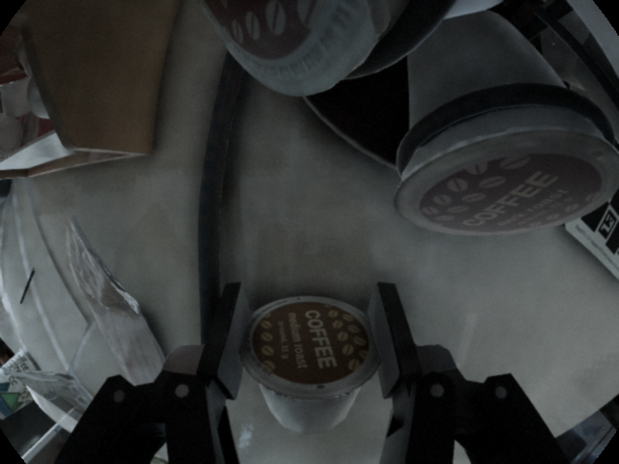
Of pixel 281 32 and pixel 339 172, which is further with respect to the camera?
pixel 339 172

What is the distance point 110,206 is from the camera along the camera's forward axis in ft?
0.372

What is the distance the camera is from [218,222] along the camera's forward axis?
0.094 m

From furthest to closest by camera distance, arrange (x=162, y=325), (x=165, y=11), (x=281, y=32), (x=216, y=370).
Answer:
1. (x=162, y=325)
2. (x=165, y=11)
3. (x=216, y=370)
4. (x=281, y=32)

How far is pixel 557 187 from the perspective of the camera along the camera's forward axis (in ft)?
0.089

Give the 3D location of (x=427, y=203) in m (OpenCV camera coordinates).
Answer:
(0.023, -0.005, 0.045)

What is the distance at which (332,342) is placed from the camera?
79 mm

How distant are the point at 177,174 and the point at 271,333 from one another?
83mm

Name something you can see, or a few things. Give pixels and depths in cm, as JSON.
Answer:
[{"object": "white pod", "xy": [302, 383], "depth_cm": 6.4}]

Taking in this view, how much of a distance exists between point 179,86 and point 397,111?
0.100 metres

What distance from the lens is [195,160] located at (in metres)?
0.103

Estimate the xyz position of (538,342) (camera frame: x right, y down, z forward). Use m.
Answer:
(0.143, 0.069, 0.100)

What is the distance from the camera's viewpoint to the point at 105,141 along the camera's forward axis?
73 millimetres

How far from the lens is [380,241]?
0.101 meters

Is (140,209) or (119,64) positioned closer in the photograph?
(119,64)

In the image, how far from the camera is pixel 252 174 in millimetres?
102

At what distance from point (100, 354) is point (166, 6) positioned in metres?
0.251

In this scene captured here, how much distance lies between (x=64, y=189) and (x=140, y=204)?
0.088 metres
